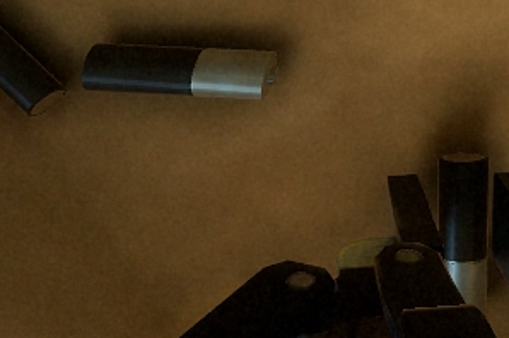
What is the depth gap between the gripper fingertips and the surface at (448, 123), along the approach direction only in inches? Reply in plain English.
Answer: Close to 0.5 inches.
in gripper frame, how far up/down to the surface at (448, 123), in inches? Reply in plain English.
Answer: Go 0.7 inches up.
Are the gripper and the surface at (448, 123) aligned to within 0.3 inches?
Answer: no
